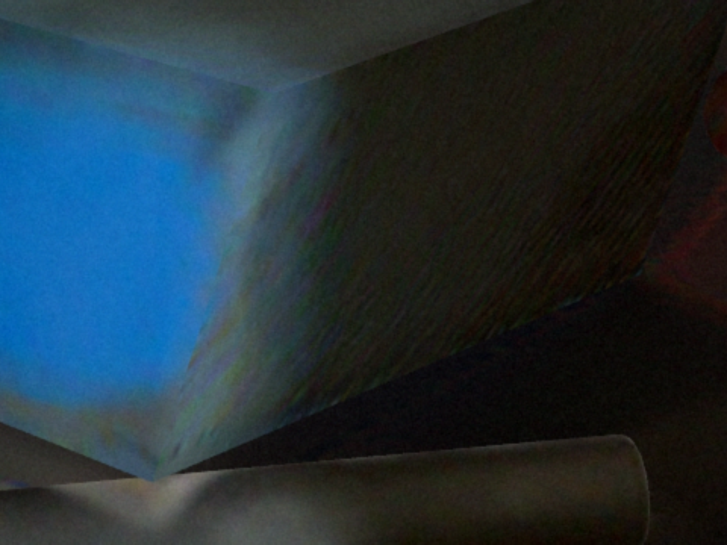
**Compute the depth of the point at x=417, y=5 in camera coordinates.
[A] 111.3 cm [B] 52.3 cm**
[B] 52.3 cm

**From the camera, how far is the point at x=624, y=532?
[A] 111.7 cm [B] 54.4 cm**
[B] 54.4 cm

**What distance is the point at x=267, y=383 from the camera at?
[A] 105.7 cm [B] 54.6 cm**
[B] 54.6 cm

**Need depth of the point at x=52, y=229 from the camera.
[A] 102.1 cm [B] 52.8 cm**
[B] 52.8 cm

